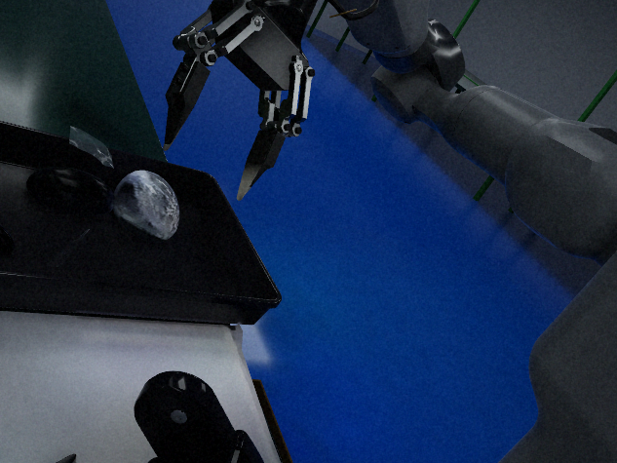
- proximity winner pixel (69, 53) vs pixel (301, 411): pixel (69, 53)
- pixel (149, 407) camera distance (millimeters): 287
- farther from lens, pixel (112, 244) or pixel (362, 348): pixel (362, 348)
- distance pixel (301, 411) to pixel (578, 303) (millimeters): 1450
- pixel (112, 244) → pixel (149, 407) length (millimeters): 488
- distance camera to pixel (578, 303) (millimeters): 460
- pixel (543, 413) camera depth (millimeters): 476
